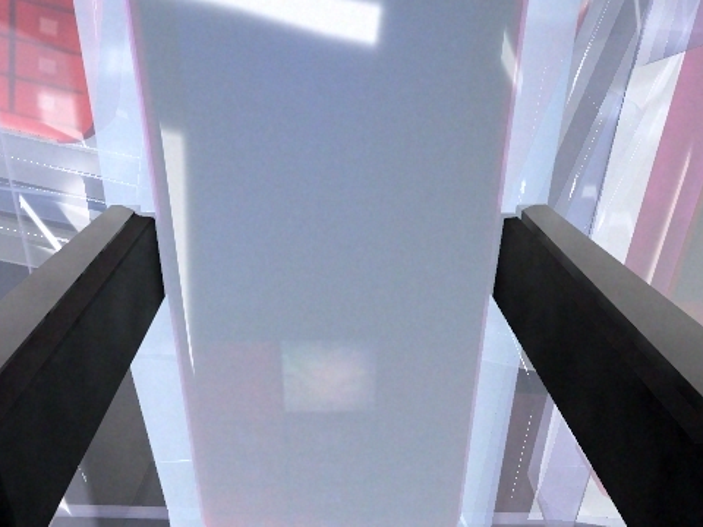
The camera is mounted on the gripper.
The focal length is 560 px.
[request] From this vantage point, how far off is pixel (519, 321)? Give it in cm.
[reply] Maybe 7.1 cm.
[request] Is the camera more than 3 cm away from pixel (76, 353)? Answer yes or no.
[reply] Yes
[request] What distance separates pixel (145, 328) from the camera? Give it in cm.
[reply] I'd say 7.0 cm.
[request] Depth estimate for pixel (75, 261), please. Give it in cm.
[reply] Approximately 6.0 cm.
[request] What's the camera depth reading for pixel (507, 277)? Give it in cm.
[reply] The camera is 7.5 cm from pixel (507, 277).
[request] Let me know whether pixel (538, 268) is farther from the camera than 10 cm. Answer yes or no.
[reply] No
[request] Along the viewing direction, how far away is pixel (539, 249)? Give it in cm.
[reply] Depth: 6.7 cm.
